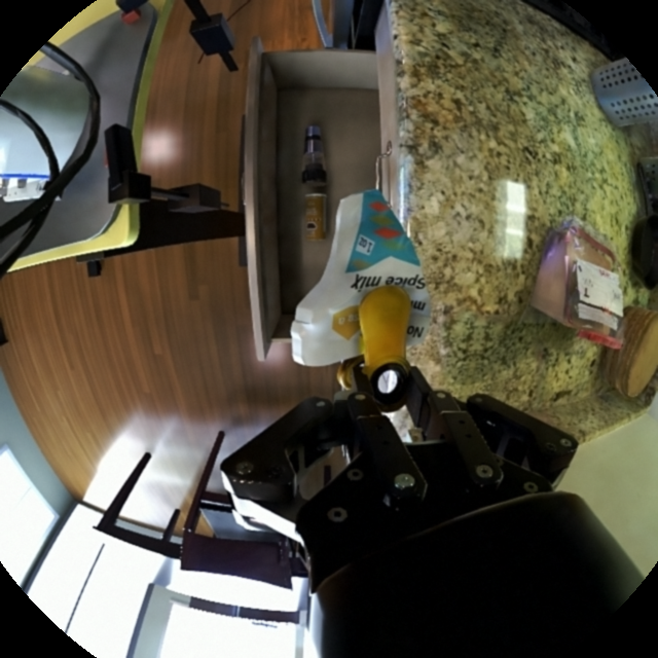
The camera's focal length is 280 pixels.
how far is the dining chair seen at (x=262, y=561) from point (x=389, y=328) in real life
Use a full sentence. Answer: The distance of point (x=389, y=328) from the dining chair seen at (x=262, y=561) is about 109.7 cm.
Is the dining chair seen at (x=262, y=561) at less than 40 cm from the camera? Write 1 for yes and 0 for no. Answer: 0
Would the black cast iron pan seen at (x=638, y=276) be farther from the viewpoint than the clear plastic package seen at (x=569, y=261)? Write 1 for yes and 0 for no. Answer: 1
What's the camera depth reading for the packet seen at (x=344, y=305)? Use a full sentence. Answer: In this image, the depth of the packet seen at (x=344, y=305) is roughly 14.0 cm.
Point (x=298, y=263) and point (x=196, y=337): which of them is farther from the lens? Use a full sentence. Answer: Between point (x=298, y=263) and point (x=196, y=337), the greater distance from the camera belongs to point (x=196, y=337).
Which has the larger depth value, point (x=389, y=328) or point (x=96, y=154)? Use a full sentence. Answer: When point (x=389, y=328) and point (x=96, y=154) are compared by camera distance, the farther is point (x=96, y=154).
